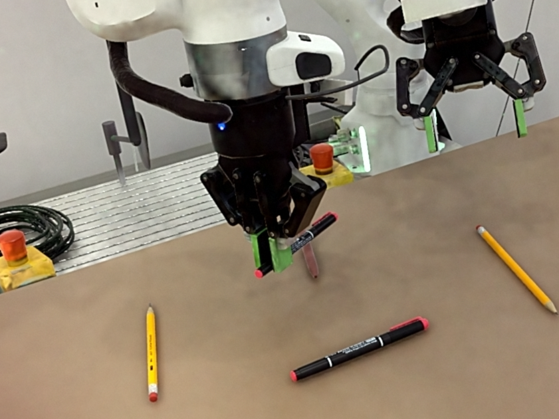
Which is the more faraway one, pixel (161, 186) or pixel (276, 148)? Answer in a sentence.

Checking pixel (161, 186) against pixel (276, 148), the farther from the camera turns out to be pixel (161, 186).

Distance of the yellow pencil at (149, 330) from the lens? Answer in a sentence.

The yellow pencil at (149, 330) appears at a camera distance of 75.5 cm.

nearer the camera? pixel (314, 364) or pixel (471, 201)
Answer in a sentence.

Of pixel (471, 201) and pixel (314, 364), the one nearer the lens is pixel (314, 364).

I need to know which is nearer the camera, pixel (31, 265) or pixel (18, 317). Answer in a sentence.

In the comparison between pixel (31, 265) and pixel (18, 317), the closer to the camera is pixel (18, 317).

